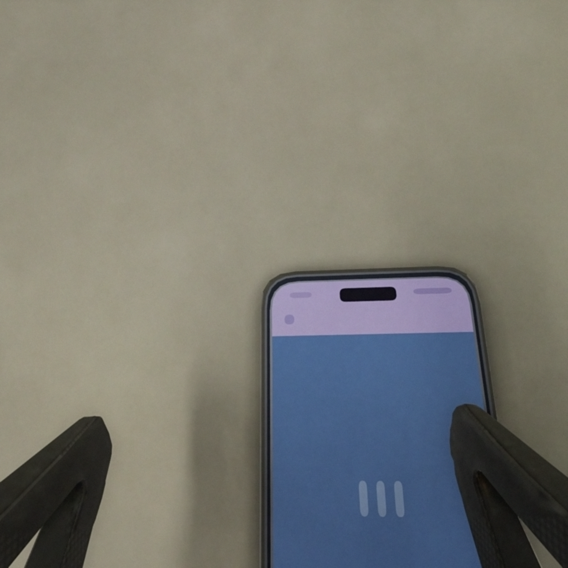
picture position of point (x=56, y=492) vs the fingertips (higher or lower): lower
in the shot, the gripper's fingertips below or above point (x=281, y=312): below
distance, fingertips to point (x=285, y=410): 1.0 inches
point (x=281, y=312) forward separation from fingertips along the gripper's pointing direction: 1.7 inches
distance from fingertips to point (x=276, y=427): 1.0 inches
